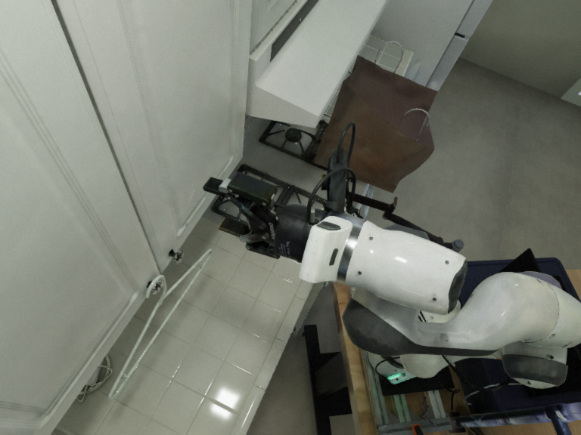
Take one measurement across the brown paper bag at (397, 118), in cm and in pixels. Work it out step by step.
Real span ≈ 34.8 cm
Edge pixels: (338, 96), (430, 131)
Apparent span = sqrt((430 - 338)^2 + (131 - 96)^2) = 98 px
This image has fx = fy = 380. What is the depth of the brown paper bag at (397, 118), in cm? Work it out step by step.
Depth = focal length * real span / apparent span = 380 * 34.8 / 98 = 134.9 cm
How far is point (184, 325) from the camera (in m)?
1.208
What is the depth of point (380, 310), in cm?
50.6
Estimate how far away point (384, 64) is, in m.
2.040
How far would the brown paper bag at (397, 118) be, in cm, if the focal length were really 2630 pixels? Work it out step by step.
Depth = focal length * real span / apparent span = 2630 * 34.8 / 98 = 933.9 cm
